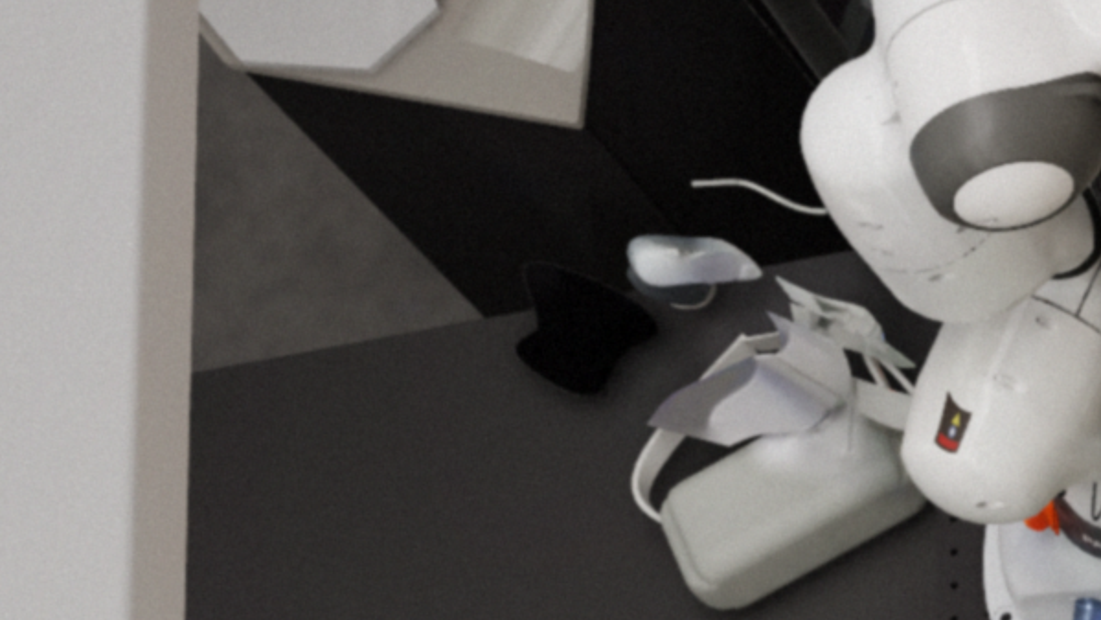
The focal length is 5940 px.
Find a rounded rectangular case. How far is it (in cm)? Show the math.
Location: (794, 477)
Edges: (648, 516), (905, 358)
Size in pixels = sqrt((905 - 648)^2 + (516 - 358)^2) = 302 px
Actual size ≈ 21.3 cm
Depth = focal length * actual size / size in pixels = 5940 * 21.3 / 302 = 418.9 cm
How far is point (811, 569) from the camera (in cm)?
406.3
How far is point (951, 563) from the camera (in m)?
4.025
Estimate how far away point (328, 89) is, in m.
4.485
